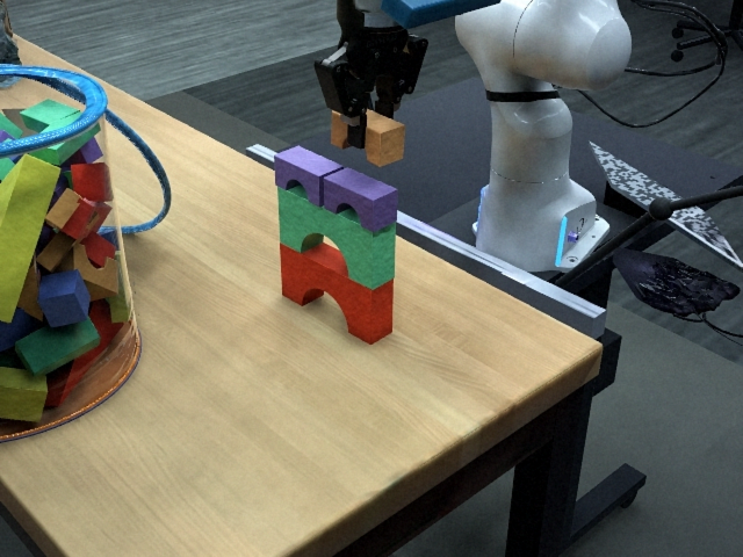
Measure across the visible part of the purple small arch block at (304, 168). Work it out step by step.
True size ≈ 4.5 cm
Endpoints: (296, 186), (313, 152)
Size in the image = √((313 - 296)² + (186 - 152)²) = 38 px
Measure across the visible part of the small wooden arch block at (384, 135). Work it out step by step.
True size ≈ 5.2 cm
Endpoints: (383, 165), (385, 117)
Size in the image = √((385 - 383)² + (165 - 117)²) = 48 px
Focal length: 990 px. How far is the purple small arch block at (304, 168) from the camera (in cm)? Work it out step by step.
Depth = focal length × true size / size in the image = 990 × 4.5 / 38 = 117.2 cm
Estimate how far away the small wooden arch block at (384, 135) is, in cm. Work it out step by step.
Depth = focal length × true size / size in the image = 990 × 5.2 / 48 = 107.2 cm
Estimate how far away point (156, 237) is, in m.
1.311
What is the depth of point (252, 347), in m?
1.102
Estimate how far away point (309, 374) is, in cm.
106.1
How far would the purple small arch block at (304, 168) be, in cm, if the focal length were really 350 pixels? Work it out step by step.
Depth = focal length × true size / size in the image = 350 × 4.5 / 38 = 41.4 cm
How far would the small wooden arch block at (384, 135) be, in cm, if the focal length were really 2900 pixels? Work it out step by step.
Depth = focal length × true size / size in the image = 2900 × 5.2 / 48 = 314.2 cm
